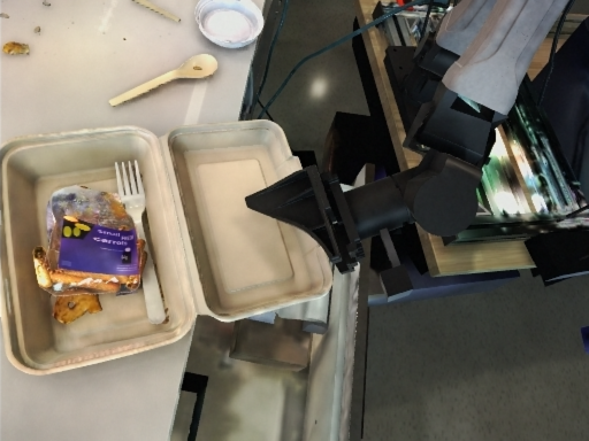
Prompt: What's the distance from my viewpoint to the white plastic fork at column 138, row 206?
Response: About 19.7 inches

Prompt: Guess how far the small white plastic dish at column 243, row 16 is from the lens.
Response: About 25.8 inches

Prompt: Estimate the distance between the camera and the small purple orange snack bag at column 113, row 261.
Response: About 17.0 inches

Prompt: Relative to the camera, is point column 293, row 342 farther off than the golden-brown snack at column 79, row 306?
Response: Yes

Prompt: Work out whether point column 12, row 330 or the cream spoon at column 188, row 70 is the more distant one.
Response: The cream spoon at column 188, row 70

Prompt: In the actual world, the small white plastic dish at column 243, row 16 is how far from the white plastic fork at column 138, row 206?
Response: About 13.1 inches

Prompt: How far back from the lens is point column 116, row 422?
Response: About 16.4 inches

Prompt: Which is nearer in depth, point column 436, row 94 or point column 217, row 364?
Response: Point column 436, row 94

